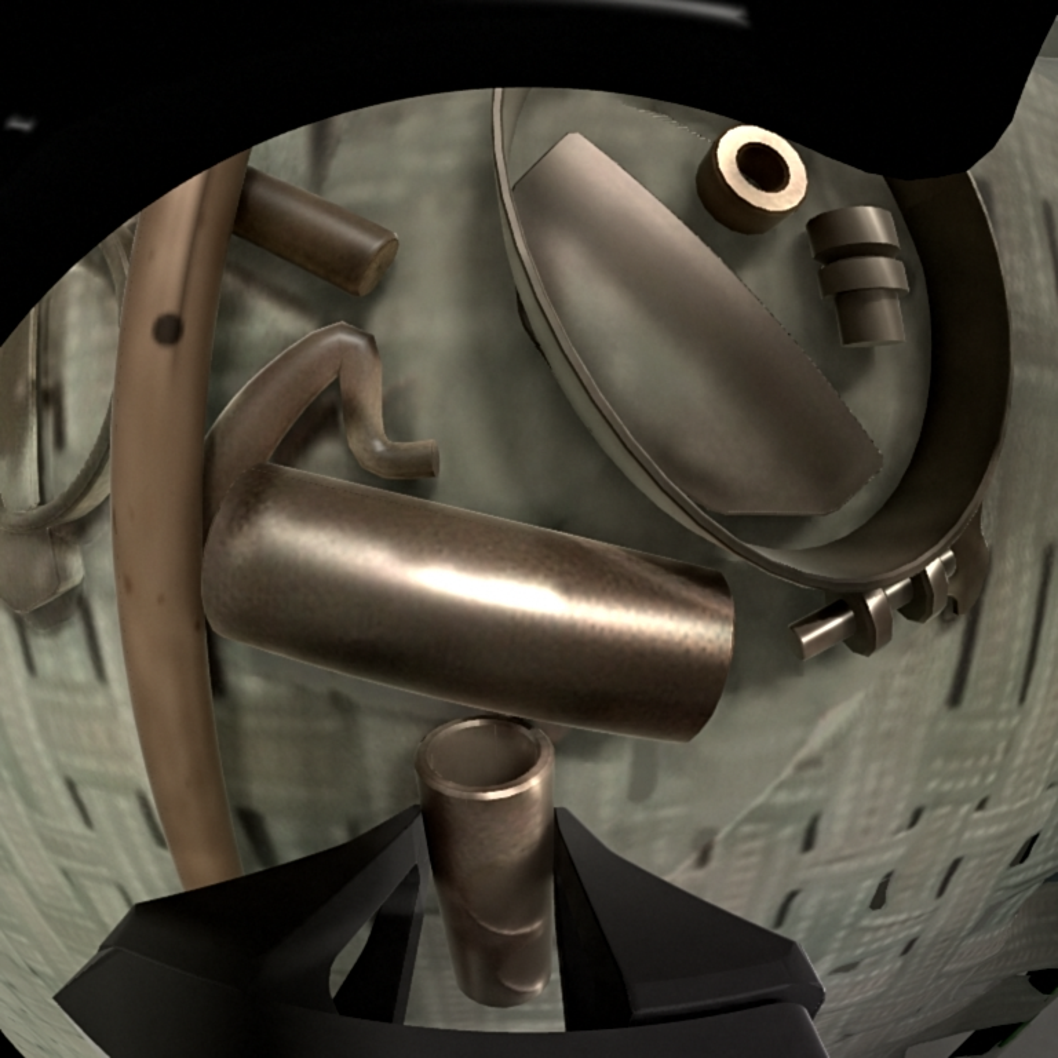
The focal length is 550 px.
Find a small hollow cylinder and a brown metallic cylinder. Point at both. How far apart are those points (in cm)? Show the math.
Small hollow cylinder: at (751, 148), depth ≈ 9.0 cm
Brown metallic cylinder: at (456, 621), depth ≈ 9.2 cm
Offset across the image ≈ 11.4 cm
Depth offset = 9.2 − 9.0 = 0.2 cm
Total distance = √(offset across the image² + depth offset²) = √(11.4² + 0.2²) = 11.4 cm
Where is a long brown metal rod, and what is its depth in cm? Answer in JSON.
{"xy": [142, 466], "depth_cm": 8.1}
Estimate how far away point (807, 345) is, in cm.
11.0
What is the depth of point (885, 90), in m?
0.011
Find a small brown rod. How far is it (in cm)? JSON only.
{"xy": [350, 258], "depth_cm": 9.2}
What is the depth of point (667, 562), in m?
0.107
